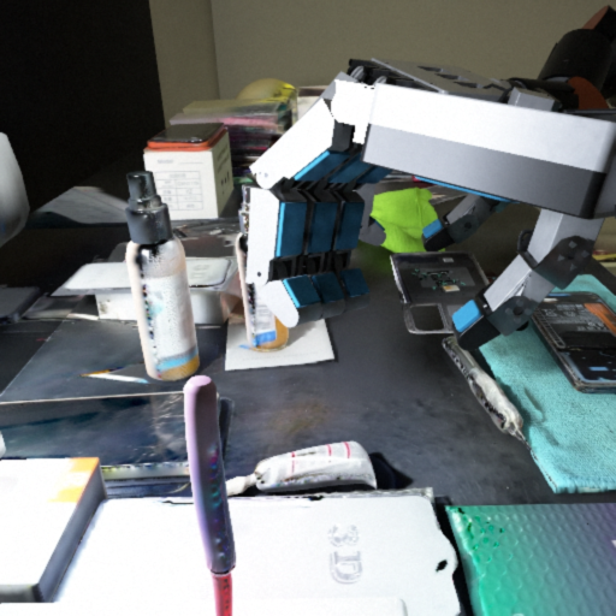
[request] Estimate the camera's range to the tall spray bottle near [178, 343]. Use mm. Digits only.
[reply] 439
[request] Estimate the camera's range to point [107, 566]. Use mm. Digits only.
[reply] 274
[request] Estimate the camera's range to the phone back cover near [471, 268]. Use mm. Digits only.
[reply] 514
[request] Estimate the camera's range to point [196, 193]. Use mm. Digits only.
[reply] 825
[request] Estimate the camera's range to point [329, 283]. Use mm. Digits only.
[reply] 387
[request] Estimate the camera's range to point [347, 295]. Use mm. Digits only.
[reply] 403
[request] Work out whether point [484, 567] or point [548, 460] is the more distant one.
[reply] point [548, 460]
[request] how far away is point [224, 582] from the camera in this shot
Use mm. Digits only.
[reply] 202
